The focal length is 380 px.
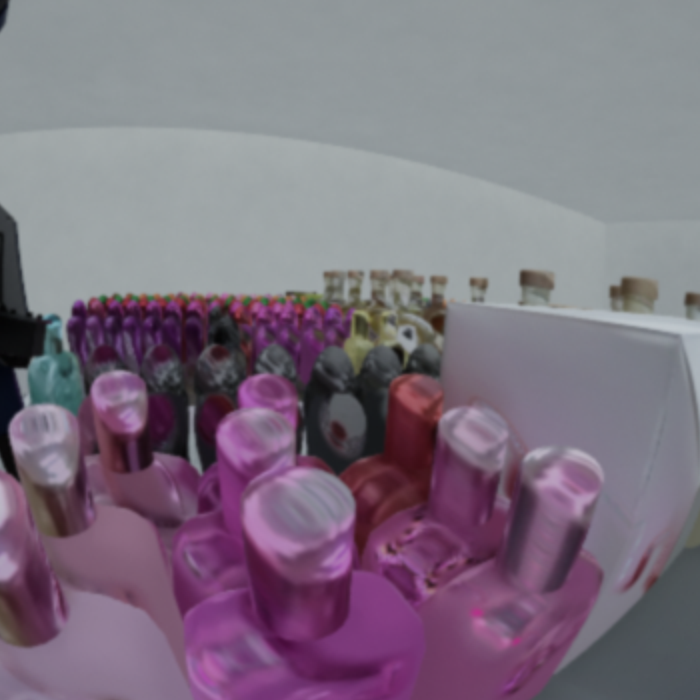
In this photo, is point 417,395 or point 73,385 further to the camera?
point 73,385

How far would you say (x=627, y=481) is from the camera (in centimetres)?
9.0

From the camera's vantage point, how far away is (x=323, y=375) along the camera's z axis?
214mm

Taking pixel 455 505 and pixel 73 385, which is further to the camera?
pixel 73 385

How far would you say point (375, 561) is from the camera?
107mm

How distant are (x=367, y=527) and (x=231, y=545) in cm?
5.9

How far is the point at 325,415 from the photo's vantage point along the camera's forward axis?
202 mm

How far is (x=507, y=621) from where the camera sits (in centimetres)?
6.8

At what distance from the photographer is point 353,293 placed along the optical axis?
71.2 centimetres

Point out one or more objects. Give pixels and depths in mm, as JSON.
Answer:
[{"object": "pink bottle", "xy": [535, 615], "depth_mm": 69}, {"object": "magenta bottle", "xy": [289, 643], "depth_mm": 62}]

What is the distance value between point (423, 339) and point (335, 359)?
1.137ft

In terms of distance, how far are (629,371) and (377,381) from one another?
0.151m

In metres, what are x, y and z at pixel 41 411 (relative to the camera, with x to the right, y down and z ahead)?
(-0.082, 0.017, 0.077)

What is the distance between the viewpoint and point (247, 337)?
0.471 metres

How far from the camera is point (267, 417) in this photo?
9.6cm

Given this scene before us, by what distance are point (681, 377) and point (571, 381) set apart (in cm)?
3.8

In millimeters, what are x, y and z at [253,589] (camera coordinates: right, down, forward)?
(-19, 47, 64)

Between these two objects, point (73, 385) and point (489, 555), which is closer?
point (489, 555)
